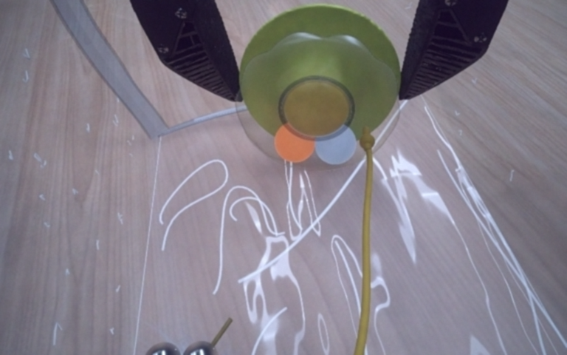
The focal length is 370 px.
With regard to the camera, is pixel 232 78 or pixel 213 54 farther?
pixel 232 78

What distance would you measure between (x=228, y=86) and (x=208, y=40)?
0.031 m

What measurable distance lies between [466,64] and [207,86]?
125 millimetres

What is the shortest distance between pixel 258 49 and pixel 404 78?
3.02 inches

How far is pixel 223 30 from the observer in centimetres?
18.5

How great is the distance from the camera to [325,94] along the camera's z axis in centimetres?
17.8

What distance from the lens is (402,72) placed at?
19.4 centimetres

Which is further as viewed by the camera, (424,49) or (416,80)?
(416,80)

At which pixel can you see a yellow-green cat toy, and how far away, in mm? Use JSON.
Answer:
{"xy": [317, 61], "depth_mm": 165}

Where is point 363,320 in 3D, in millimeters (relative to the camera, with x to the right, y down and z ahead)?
(25, 45, 117)

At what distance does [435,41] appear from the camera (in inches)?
6.06

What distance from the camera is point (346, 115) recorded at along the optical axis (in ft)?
0.615

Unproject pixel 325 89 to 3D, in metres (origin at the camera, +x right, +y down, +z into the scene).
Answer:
(0.020, -0.042, 0.177)

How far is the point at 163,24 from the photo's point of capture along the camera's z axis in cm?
15.6

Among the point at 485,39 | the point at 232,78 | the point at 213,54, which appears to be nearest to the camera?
the point at 485,39

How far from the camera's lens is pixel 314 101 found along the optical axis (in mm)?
179

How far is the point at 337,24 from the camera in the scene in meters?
0.180

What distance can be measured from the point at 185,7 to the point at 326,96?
73 millimetres
